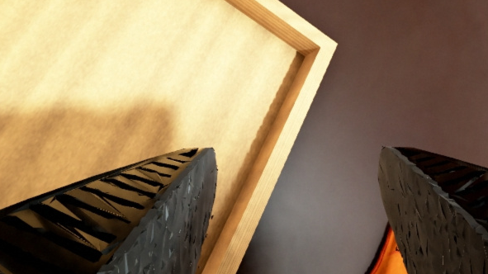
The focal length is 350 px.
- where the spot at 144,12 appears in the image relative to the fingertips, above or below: Above
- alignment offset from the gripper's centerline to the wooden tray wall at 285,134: Left 0.1 inches, then down 1.3 inches
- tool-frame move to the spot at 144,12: Left 2.7 inches, then up 0.8 inches, then forward 4.0 inches
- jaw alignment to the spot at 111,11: Left 3.2 inches, then up 0.9 inches
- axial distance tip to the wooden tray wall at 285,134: 3.2 inches
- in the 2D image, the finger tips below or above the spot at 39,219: Above
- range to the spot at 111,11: 6.3 inches
